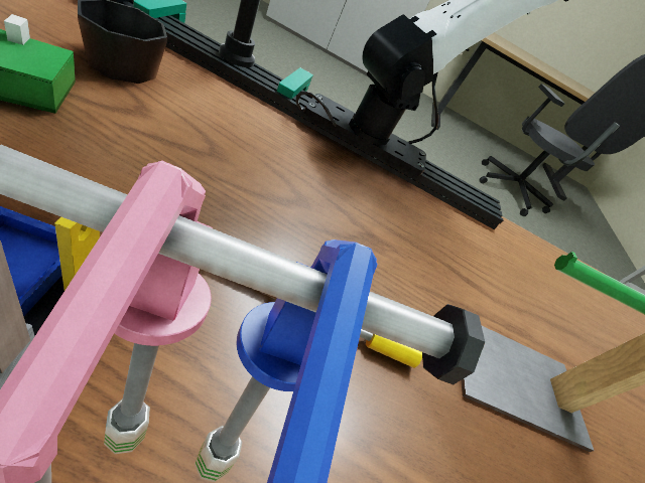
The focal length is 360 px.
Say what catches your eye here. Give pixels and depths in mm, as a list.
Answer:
- bin (123, 44): 390 mm
- octagonal hollow cylinder (115, 435): 145 mm

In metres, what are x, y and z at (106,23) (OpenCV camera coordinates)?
(-0.265, -0.267, 0.436)

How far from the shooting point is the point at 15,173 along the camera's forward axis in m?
0.068

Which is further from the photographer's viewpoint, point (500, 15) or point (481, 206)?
point (481, 206)

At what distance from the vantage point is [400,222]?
0.464 metres

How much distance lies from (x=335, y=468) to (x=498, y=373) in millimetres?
198

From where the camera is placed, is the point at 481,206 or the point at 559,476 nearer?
the point at 559,476

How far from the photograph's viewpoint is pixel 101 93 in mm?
395

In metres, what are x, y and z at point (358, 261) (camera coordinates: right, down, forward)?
(0.007, 0.004, 0.074)

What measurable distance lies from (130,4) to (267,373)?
629 mm

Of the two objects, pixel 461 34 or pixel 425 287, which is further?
pixel 461 34

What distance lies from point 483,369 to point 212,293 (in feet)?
0.858

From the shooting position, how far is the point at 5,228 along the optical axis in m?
0.248

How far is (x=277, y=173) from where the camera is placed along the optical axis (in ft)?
1.402

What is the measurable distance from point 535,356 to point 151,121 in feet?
1.623

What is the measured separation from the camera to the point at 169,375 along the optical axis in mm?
232

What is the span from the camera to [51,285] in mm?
235

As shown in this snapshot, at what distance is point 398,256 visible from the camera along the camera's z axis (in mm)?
415
